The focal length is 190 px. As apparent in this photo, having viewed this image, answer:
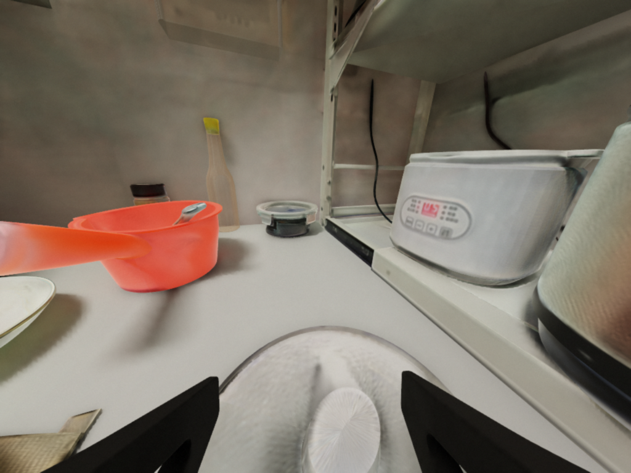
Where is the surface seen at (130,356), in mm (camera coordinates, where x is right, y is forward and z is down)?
(-165, 166, 108)

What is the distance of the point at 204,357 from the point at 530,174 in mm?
342

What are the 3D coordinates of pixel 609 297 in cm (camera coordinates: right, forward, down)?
(15.7, 9.9, 3.2)

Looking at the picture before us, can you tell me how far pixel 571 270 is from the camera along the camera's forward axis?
0.119 m

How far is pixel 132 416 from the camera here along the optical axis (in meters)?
0.128

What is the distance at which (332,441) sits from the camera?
81mm

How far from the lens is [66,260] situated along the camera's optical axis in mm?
136

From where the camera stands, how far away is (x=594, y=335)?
104 mm

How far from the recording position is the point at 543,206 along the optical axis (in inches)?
7.12

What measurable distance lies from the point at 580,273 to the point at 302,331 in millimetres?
190

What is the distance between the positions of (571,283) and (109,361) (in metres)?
0.353

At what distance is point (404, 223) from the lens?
277 mm

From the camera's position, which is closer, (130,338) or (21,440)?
(21,440)

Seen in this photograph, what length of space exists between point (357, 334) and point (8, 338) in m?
0.294

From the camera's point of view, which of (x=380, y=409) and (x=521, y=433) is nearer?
(x=380, y=409)

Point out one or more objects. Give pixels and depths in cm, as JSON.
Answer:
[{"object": "red plastic scoop", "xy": [132, 234], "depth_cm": 20.9}, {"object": "translucent bottle", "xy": [225, 184], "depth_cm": 42.4}, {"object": "white small cooker", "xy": [475, 219], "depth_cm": 20.0}]

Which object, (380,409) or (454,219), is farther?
(454,219)

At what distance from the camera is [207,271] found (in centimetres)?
29.2
